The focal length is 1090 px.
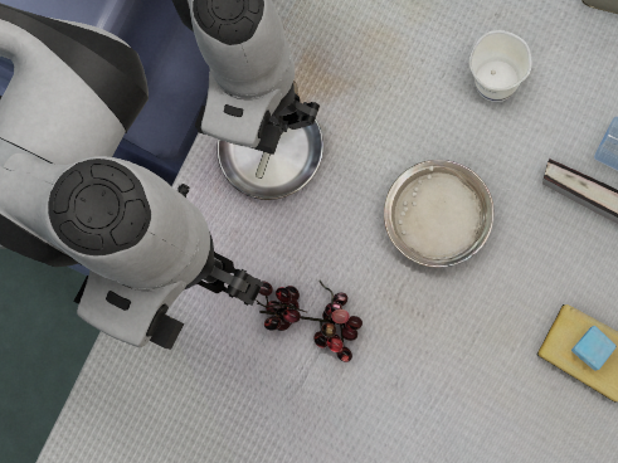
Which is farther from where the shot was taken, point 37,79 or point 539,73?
point 539,73

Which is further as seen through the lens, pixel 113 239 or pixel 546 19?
pixel 546 19

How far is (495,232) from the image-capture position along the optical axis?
1367 mm

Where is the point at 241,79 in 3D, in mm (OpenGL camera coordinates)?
(-69, 155, -1113)

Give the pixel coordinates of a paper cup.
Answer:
(483, 58)

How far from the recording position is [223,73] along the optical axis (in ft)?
3.63

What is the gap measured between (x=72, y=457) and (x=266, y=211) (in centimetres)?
39.7

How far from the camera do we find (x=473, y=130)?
139.0 cm

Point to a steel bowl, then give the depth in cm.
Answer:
(390,210), 135.2 cm

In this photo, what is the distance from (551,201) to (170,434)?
562mm

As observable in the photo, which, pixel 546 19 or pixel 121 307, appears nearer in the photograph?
pixel 121 307

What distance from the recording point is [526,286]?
4.435ft

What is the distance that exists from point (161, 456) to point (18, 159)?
0.67m

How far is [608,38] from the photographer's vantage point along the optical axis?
1.39 m

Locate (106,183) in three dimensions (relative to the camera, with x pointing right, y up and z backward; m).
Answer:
(-0.143, 0.034, -0.770)

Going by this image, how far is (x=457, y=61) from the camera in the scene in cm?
140.7

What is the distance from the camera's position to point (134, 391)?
4.592 ft

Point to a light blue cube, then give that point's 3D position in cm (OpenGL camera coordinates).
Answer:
(597, 347), at (33.5, -13.5, -126.5)

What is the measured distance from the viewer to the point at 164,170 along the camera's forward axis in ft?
5.86

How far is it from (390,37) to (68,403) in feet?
2.07
